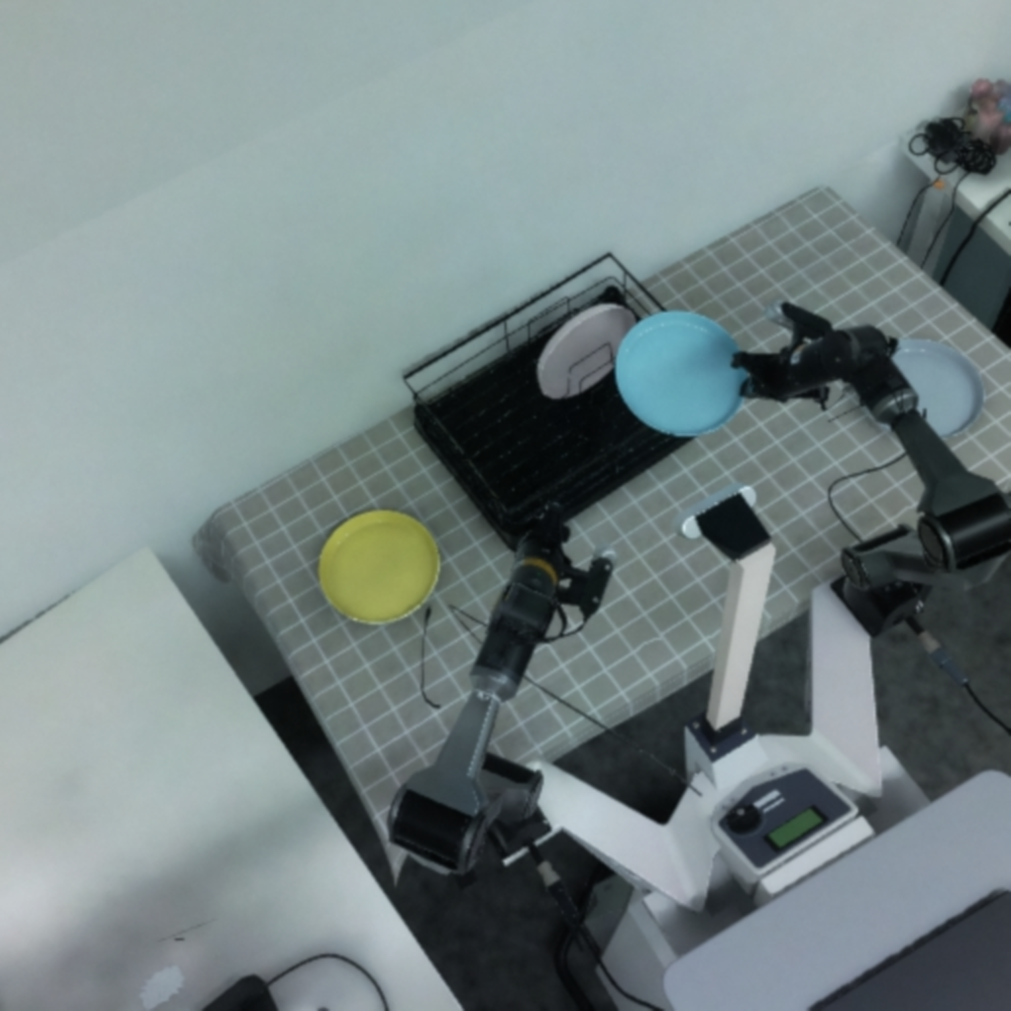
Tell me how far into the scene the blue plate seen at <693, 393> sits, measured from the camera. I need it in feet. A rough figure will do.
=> 6 feet
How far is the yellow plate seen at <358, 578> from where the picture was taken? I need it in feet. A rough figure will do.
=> 6 feet
